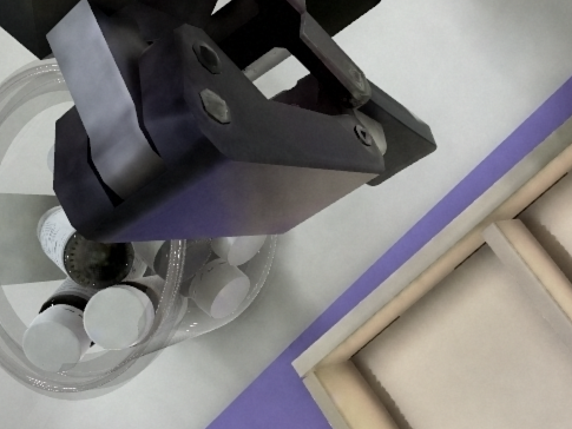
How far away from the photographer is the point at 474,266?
10.94 inches

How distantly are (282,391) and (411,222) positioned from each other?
91 millimetres

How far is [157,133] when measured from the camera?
110mm

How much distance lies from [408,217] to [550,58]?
7.8 cm

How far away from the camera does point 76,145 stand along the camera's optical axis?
0.119 m

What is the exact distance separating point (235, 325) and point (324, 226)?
0.203 ft

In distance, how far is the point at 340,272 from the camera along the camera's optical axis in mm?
314

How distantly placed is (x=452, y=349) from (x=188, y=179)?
0.196 m

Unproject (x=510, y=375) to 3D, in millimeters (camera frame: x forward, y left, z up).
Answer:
(272, -79, -57)

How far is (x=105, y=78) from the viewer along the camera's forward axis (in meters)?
0.115

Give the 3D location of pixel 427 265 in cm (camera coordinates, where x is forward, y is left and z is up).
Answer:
(26.0, -4.7, -1.7)

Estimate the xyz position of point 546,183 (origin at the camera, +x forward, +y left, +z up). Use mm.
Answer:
(255, -86, 10)

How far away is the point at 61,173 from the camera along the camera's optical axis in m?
0.119

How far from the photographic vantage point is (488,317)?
0.276 meters

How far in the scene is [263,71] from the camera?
16.9 centimetres

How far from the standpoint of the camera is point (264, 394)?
0.333 metres
